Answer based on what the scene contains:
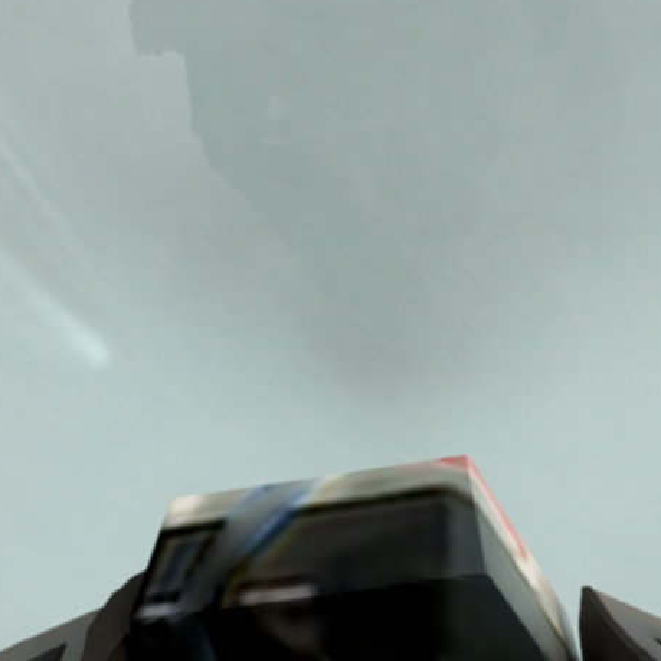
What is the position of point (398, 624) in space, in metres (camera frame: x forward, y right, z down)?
(0.071, 0.006, 0.027)

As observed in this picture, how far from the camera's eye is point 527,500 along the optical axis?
169 mm

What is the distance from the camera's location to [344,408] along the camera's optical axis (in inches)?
6.15

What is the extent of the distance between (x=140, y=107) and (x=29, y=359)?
0.183 ft

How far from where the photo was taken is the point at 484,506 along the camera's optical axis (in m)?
0.079

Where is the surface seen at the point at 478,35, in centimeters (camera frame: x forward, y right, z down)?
(11.9, 2.3, -4.5)

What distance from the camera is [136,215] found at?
135 millimetres

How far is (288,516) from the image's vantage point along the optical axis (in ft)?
0.262

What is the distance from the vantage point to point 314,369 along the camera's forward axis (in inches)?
5.96

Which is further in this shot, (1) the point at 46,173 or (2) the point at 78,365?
(2) the point at 78,365

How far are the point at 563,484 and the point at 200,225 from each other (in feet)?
0.308

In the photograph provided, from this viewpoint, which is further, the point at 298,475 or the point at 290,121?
the point at 298,475

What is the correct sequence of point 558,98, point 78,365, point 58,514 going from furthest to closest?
point 58,514 → point 78,365 → point 558,98

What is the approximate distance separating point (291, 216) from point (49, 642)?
80 mm

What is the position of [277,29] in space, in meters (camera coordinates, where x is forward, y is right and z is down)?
(0.119, -0.008, -0.046)

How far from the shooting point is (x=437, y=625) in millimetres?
71

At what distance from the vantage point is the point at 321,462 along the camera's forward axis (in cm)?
16.4

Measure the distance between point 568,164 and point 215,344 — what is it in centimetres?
7.1

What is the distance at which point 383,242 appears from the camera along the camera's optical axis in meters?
0.137

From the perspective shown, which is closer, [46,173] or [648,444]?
[46,173]

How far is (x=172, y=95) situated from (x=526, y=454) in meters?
0.099

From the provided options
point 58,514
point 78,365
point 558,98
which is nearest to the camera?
point 558,98
